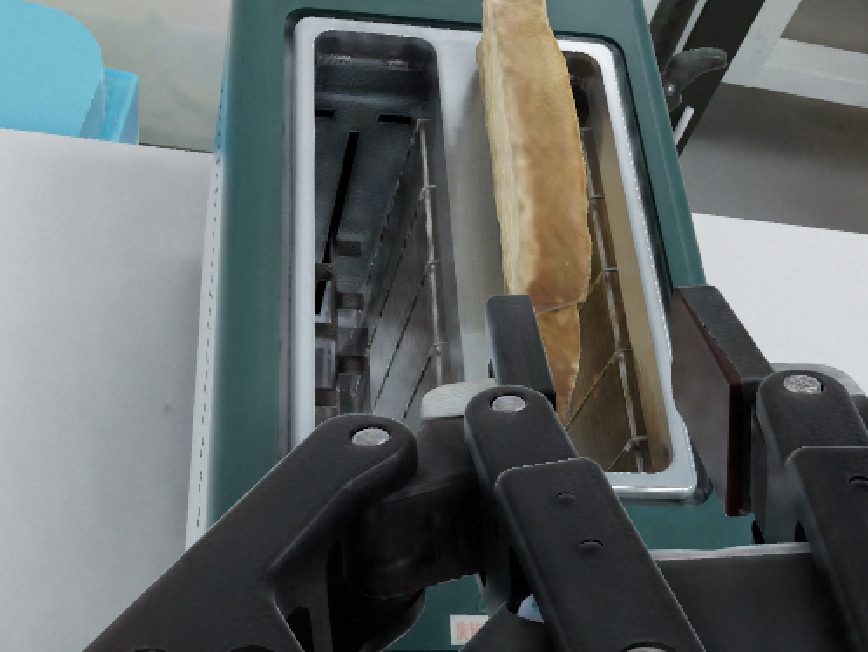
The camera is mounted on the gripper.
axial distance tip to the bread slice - 7 centimetres
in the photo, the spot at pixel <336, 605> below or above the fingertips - below
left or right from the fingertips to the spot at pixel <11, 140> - left
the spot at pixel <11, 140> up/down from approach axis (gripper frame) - down 5 centimetres
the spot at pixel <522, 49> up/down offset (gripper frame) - up 3 centimetres
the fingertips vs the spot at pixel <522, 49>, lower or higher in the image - lower
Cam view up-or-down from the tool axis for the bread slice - up
